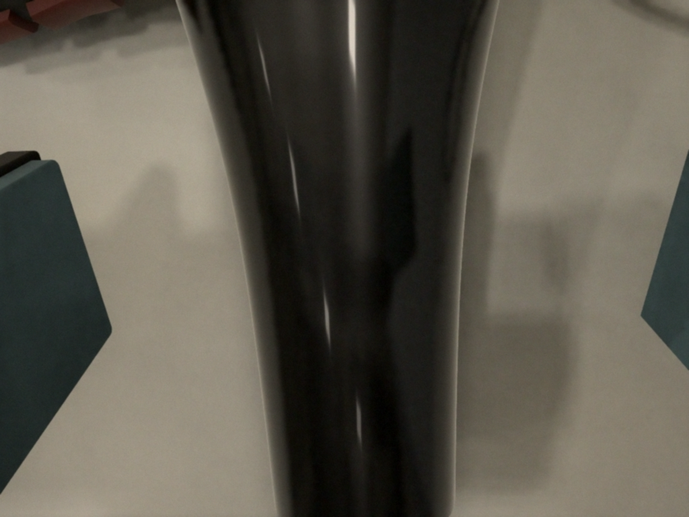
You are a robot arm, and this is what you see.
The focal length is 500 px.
i need the depth for the point at (398, 188)
Spell it out. -> nine centimetres
Determine the distance from the point at (530, 83) to the point at (89, 68). Spell it out. -> thirteen centimetres
Let me know the depth of the point at (621, 112). Spell it out. -> fifteen centimetres
Calculate the distance from the point at (124, 267) to the point at (231, 234). Spell it out. -> three centimetres
Looking at this photo, what's the depth of the point at (89, 68)? Spell it out. -> fifteen centimetres
please estimate depth for the point at (124, 267)
Spell it out. -> fifteen centimetres
The point at (621, 94) is how far from the camera? Spell it out. -> fifteen centimetres
At what distance from the camera does the point at (231, 234) appear? Spell it out. -> fifteen centimetres
